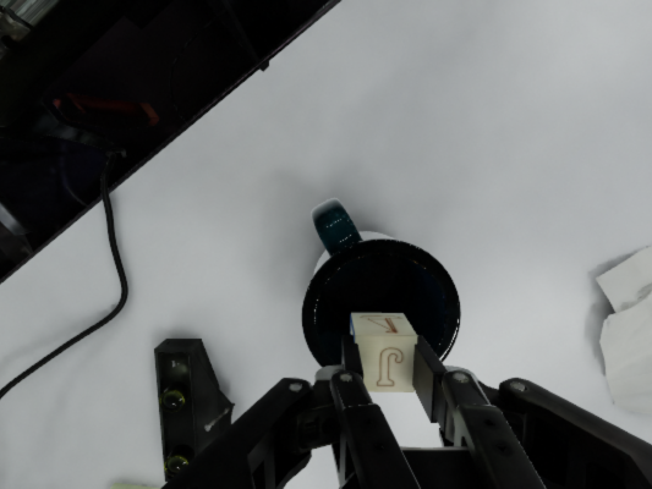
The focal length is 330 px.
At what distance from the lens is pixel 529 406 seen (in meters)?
0.105

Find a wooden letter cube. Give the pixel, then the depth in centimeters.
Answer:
[390,339], 15.2 centimeters

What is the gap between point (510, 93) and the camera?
278mm

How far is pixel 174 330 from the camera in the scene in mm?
309

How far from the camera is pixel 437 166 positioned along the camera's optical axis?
28.7cm

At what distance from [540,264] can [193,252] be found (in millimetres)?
318

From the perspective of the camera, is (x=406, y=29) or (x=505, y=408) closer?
(x=505, y=408)

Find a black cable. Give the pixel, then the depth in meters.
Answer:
(118, 308), 0.299 meters

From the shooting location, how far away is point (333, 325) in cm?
27.1

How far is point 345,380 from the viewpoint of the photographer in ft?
0.379

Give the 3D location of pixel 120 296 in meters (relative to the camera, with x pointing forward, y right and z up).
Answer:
(0.304, -0.191, -0.048)

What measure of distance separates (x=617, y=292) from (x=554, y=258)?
0.060 m

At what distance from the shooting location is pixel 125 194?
0.291 meters

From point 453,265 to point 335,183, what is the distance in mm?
131

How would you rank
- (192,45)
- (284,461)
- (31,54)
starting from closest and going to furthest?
(284,461)
(31,54)
(192,45)

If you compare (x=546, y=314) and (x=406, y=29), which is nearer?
(x=406, y=29)

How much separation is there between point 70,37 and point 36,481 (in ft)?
1.382

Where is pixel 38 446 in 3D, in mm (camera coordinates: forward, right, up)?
(327, -286, -202)

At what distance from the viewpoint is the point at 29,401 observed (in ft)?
1.050
